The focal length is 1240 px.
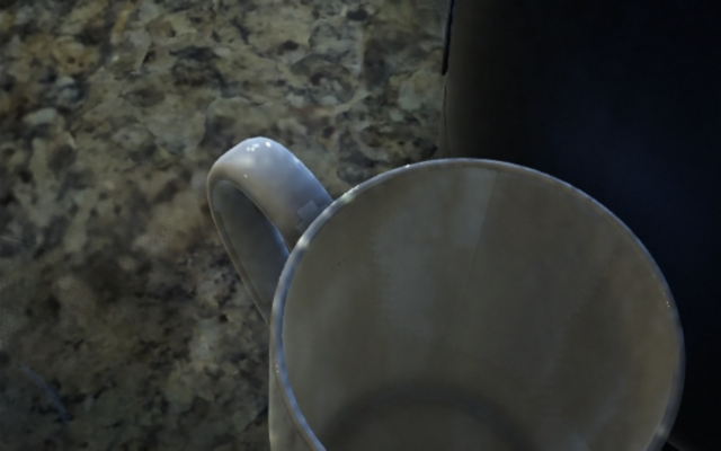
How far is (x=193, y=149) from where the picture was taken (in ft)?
1.404

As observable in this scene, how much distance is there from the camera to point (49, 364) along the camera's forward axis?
0.385 meters

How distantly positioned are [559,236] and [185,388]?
142 mm

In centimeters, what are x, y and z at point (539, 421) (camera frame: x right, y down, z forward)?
(5.2, 5.7, 36.0)

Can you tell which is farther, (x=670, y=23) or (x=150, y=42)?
(x=150, y=42)

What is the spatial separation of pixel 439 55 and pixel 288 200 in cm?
17.7

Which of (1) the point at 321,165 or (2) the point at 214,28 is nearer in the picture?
(1) the point at 321,165

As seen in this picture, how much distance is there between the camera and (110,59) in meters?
0.446

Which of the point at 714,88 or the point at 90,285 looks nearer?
the point at 714,88

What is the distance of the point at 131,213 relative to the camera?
414 mm

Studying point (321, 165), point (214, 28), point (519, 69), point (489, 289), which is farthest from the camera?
point (214, 28)

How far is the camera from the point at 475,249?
1.041ft

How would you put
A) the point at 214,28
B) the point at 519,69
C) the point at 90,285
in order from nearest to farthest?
1. the point at 519,69
2. the point at 90,285
3. the point at 214,28

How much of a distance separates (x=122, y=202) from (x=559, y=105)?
18.0 centimetres

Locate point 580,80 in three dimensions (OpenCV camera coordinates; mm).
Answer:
(49, -32, 277)

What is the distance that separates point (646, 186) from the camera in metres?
0.283

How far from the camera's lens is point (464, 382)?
37.3cm

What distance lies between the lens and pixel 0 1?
0.456 m

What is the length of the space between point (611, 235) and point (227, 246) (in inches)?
4.17

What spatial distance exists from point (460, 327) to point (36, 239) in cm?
14.8

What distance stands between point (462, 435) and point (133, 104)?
16.6 centimetres

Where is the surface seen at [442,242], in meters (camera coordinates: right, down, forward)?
(0.021, 0.004, 0.315)

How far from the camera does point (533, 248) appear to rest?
1.009ft
